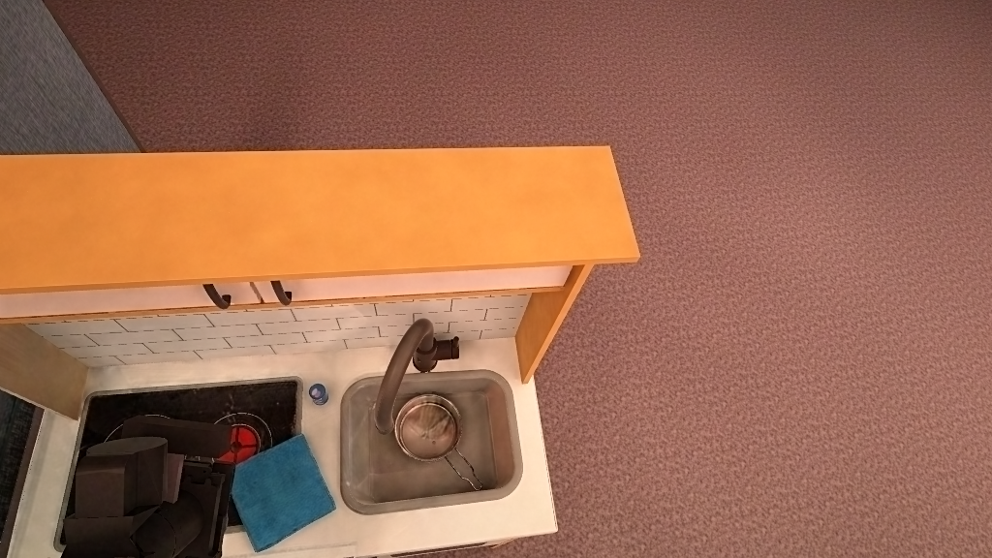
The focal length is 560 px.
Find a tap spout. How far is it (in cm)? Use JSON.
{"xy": [385, 397], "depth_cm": 63.0}
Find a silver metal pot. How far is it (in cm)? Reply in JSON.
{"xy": [433, 414], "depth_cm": 85.8}
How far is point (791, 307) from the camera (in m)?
1.72
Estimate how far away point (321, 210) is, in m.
0.43
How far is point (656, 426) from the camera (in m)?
1.49
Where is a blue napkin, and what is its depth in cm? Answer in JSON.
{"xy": [264, 488], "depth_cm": 71.2}
